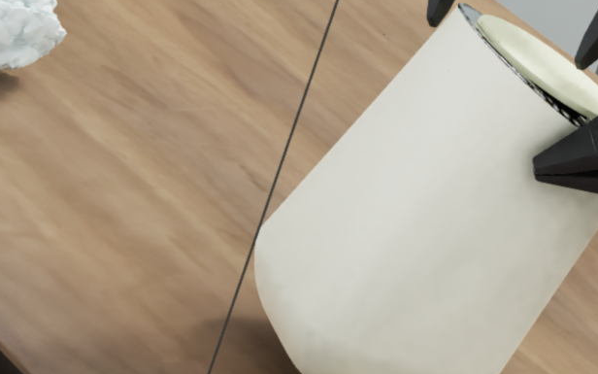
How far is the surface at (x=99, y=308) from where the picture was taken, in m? about 1.64 m
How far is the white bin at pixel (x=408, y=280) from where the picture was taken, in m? about 1.57 m
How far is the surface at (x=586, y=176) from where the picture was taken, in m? about 1.54 m
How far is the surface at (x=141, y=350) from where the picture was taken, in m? about 1.61 m
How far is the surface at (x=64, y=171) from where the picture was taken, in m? about 1.78 m
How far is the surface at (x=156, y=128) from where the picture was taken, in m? about 1.88 m
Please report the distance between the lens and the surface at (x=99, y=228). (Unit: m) about 1.73 m
